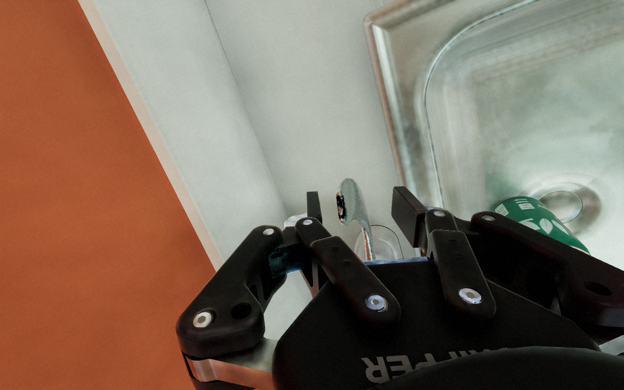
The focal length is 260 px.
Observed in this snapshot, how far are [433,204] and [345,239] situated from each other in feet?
0.310

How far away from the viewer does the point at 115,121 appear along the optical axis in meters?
0.160

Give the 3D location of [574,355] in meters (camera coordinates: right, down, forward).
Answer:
(0.035, 0.022, 0.036)

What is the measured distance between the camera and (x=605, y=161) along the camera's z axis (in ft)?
0.881

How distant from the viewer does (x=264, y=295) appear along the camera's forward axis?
0.364 ft

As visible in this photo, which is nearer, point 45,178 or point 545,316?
point 545,316

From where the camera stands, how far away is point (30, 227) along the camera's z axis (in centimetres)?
11.9

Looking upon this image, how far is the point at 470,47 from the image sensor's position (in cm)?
25.3

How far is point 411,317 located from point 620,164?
34.9 cm

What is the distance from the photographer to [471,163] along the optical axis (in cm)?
30.9

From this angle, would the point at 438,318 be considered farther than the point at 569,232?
No

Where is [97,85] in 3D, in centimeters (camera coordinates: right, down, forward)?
(-12.5, -6.4, 15.4)

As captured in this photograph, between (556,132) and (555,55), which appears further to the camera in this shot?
(556,132)

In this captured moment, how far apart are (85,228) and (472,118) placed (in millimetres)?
349

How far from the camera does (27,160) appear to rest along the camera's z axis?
12.2 centimetres

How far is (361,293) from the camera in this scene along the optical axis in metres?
0.073

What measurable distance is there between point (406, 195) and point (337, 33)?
14.4 cm

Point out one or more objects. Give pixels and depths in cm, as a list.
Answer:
- faucet handle (350,204): 15.3 cm
